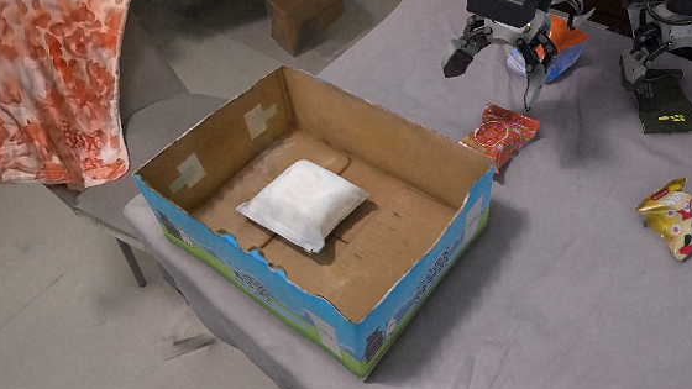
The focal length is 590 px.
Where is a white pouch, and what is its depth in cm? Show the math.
Pixel: (329, 196)
Edge pixels: (283, 237), (323, 167)
Size in pixels = sqrt((323 - 283)^2 + (237 - 167)^2) = 81 px
Actual size: about 10.4 cm
Distance = focal length * actual size / size in pixels = 590 * 10.4 / 81 = 75.8 cm
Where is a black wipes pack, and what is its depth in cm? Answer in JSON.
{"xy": [655, 100], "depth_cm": 86.2}
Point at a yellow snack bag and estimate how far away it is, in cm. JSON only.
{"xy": [672, 209], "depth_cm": 70.1}
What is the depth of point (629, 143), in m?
0.823
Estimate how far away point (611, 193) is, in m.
0.770
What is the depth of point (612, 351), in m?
0.638
